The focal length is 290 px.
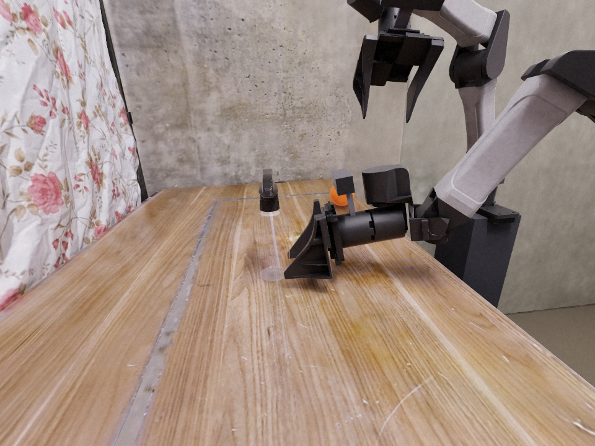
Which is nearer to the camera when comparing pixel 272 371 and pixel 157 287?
pixel 272 371

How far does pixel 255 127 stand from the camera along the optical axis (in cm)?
114.4

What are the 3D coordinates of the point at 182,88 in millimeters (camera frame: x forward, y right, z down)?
(1068, -427, -502)

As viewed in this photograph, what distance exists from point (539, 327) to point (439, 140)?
1222 millimetres

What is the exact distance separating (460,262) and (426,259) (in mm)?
347

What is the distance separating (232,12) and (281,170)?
0.58 meters

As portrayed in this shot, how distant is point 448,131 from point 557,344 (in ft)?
4.07

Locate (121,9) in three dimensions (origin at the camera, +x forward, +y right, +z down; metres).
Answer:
(0.967, -0.590, -0.719)

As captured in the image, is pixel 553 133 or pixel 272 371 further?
pixel 553 133

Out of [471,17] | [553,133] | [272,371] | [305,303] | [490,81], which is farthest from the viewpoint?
[553,133]

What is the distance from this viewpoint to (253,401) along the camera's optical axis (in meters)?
0.29

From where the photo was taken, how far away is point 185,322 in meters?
0.41

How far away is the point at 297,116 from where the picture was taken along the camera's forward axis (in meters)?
1.15

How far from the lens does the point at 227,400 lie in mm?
293

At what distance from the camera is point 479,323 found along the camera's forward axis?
0.38 m

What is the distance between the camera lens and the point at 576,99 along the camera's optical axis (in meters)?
0.32

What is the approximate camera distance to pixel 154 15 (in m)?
0.98
